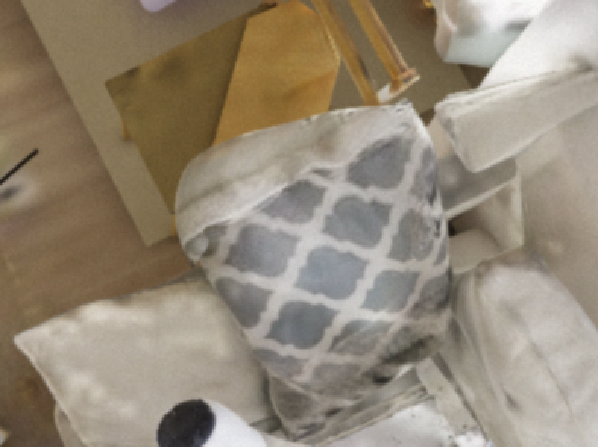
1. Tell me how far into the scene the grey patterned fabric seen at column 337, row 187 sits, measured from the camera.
1.82m
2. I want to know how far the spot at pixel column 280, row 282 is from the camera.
1.80m
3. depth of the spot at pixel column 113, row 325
1.83m
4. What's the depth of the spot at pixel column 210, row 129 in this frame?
2.22m
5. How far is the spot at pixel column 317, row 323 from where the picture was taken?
1.83m
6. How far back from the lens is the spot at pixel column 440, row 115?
1.91m
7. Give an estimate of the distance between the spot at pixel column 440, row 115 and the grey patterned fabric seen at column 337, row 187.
0.21m
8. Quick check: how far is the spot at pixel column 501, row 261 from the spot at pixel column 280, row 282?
0.31m
